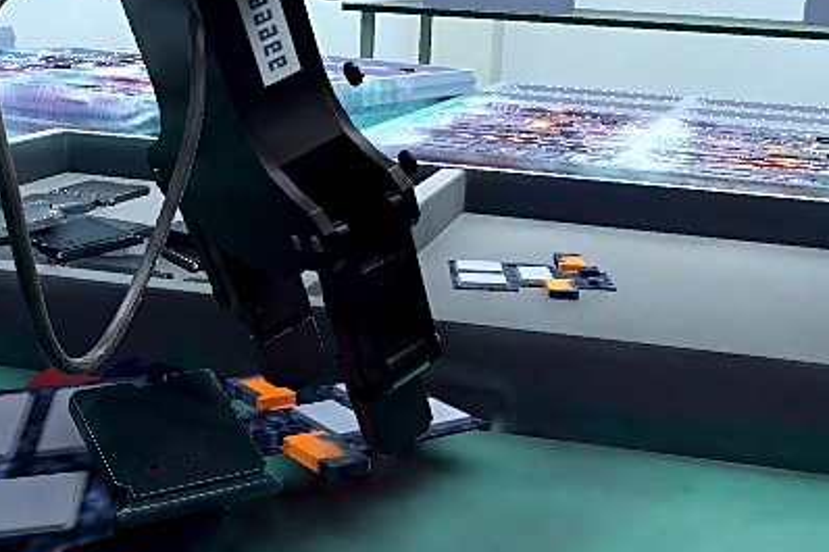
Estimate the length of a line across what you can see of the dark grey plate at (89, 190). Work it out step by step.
True size ≈ 4.4 cm
Edges: (58, 187), (141, 197)
Size in the image = √((141 - 58)² + (197 - 187)²) = 84 px
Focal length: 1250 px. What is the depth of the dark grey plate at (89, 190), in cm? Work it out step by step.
Distance = focal length × true size / size in the image = 1250 × 4.4 / 84 = 65.5 cm
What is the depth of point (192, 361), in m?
0.405
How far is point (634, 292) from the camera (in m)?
0.530
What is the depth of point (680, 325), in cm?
48.2
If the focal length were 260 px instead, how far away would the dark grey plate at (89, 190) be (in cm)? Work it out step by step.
Distance = focal length × true size / size in the image = 260 × 4.4 / 84 = 13.6 cm
